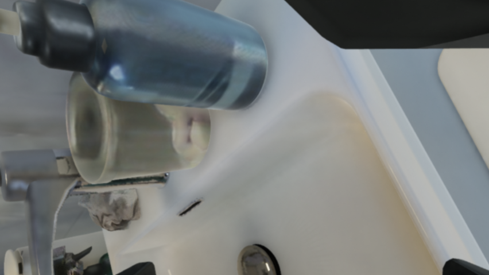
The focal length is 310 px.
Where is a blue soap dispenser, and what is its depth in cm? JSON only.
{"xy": [170, 45], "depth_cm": 17.0}
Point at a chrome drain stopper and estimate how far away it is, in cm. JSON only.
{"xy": [252, 267], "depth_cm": 37.0}
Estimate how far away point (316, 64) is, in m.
0.20
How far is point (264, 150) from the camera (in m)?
0.28
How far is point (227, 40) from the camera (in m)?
0.20
